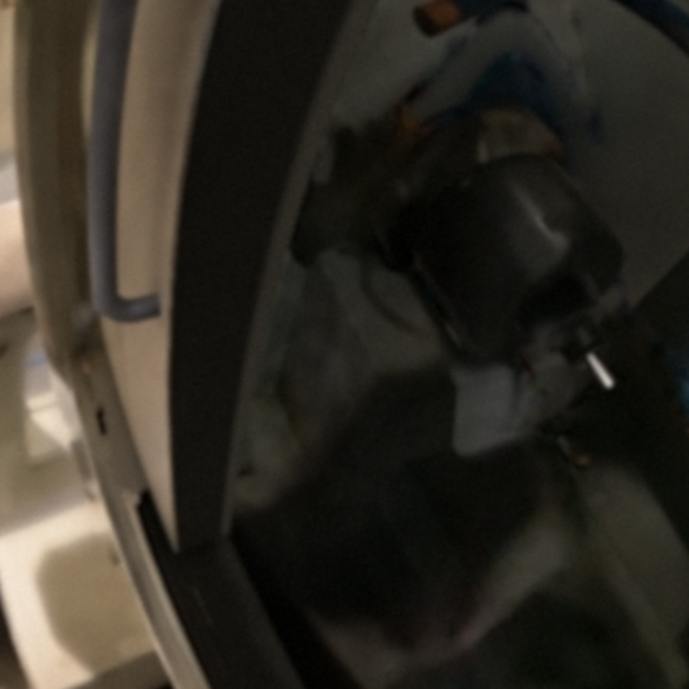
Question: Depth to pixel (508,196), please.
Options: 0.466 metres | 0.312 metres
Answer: 0.466 metres

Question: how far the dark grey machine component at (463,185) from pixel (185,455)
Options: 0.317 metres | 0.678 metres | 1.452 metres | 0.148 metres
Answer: 0.317 metres

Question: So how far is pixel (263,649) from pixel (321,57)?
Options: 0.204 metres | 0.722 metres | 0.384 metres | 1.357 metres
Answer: 0.384 metres

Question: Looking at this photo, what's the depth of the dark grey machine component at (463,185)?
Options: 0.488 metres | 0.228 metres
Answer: 0.488 metres

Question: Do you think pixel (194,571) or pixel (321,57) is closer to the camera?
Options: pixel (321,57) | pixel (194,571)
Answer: pixel (321,57)

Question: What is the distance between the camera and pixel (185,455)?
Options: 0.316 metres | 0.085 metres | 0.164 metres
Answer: 0.316 metres

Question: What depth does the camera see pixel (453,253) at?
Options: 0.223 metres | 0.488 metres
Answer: 0.488 metres

